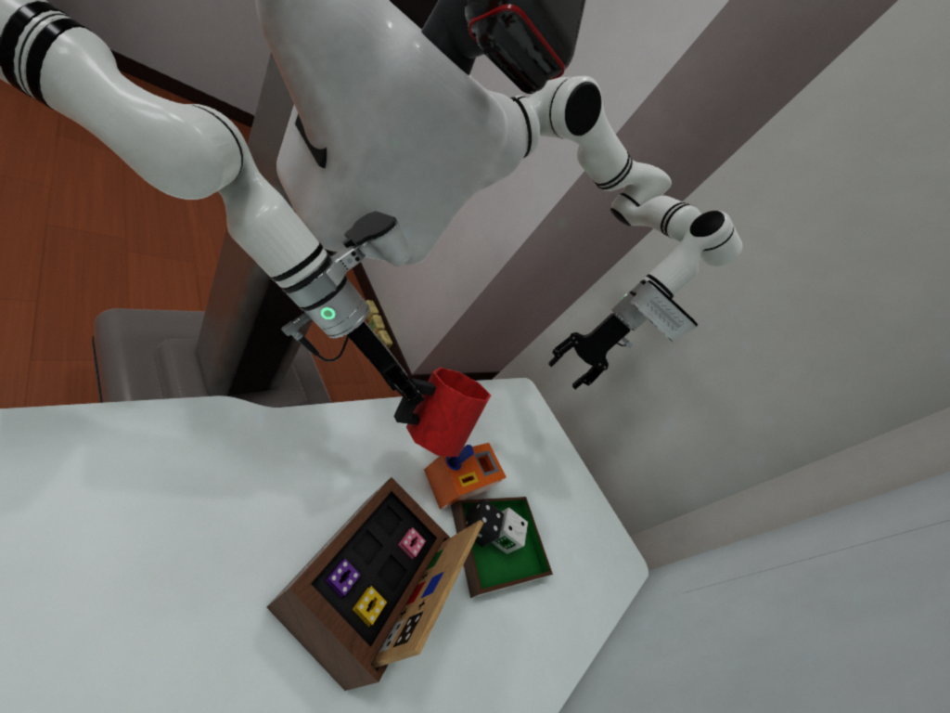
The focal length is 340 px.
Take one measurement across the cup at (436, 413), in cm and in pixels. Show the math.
Actual size ≈ 13.2 cm
Edge pixels: (420, 445), (459, 372)
Size in pixels = sqrt((459 - 420)^2 + (445 - 372)^2) = 83 px
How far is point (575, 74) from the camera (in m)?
1.163
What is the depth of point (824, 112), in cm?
71.7
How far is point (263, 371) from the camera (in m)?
0.868
